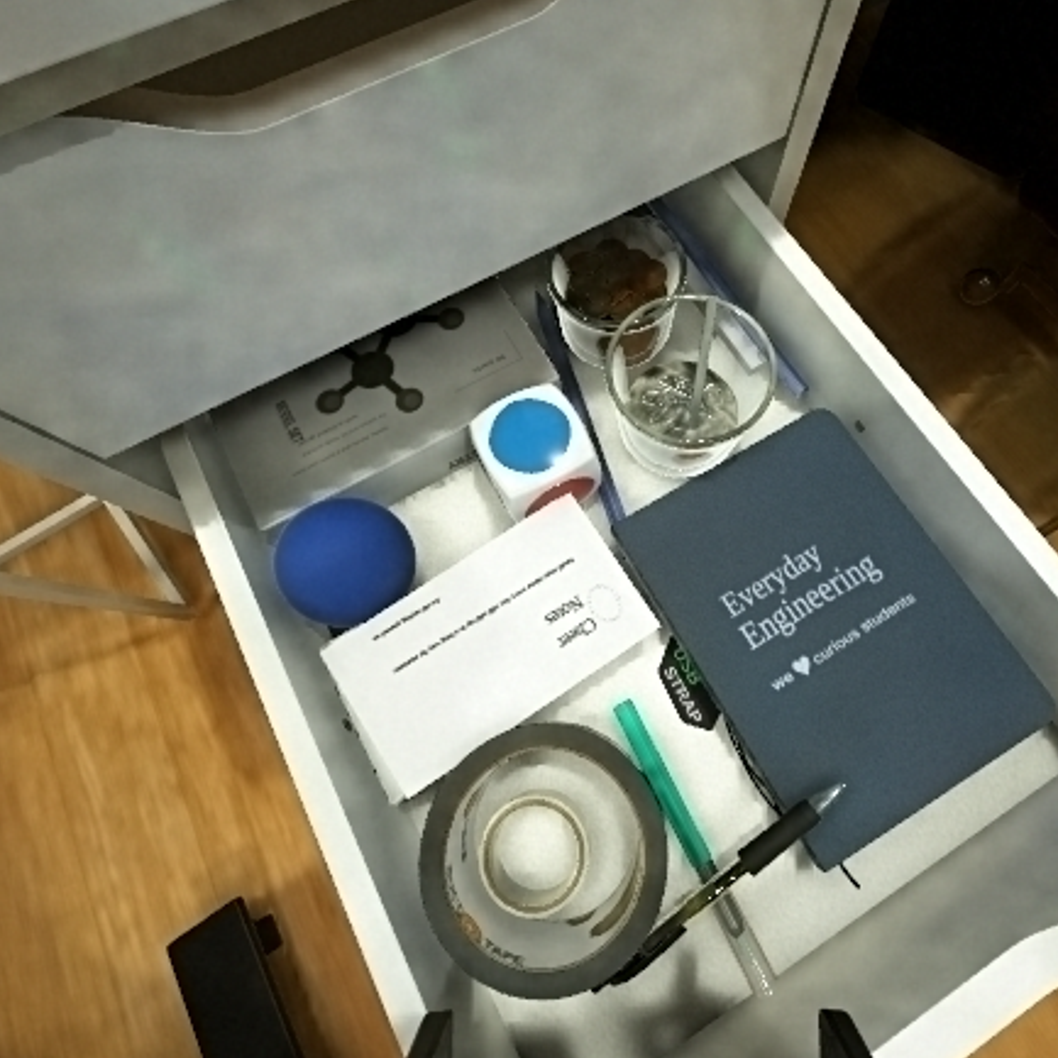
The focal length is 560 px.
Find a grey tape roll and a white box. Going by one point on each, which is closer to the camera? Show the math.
Grey tape roll: pixel (616, 929), depth ≈ 21.6 cm
White box: pixel (526, 587), depth ≈ 26.5 cm
Compare the depths: 21.6 < 26.5
Closer: grey tape roll
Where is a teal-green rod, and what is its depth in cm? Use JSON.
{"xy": [658, 783], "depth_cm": 26.4}
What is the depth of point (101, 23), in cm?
11.2
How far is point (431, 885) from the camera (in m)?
0.22
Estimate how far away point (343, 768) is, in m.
0.23
